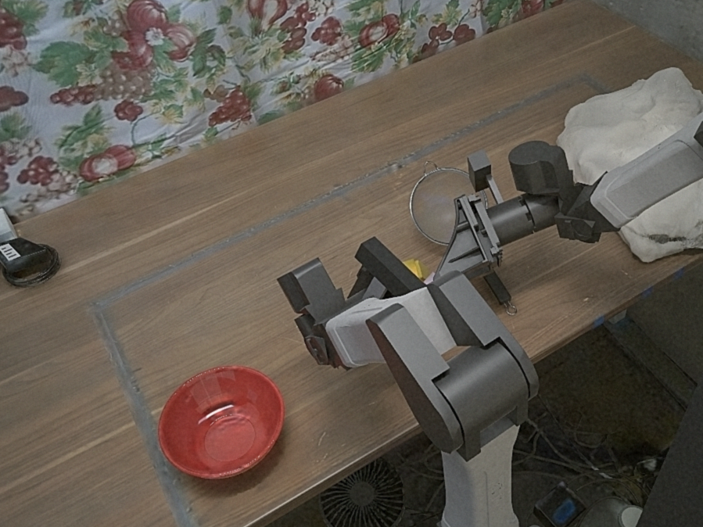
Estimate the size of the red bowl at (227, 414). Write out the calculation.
Real size ≈ 16.1 cm
Opposite edges: (176, 467), (267, 376)
Size in the image = sqrt((267 - 176)^2 + (467 - 376)^2) = 129 px
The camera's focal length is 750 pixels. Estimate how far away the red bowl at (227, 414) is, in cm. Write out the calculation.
Distance from the camera = focal length * real size / size in the image = 750 * 16.1 / 129 = 93.6 cm
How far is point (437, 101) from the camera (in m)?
1.516
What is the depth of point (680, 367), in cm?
206.3
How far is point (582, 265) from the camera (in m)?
1.194
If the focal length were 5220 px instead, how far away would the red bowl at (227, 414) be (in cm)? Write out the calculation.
Distance from the camera = focal length * real size / size in the image = 5220 * 16.1 / 129 = 651.5 cm
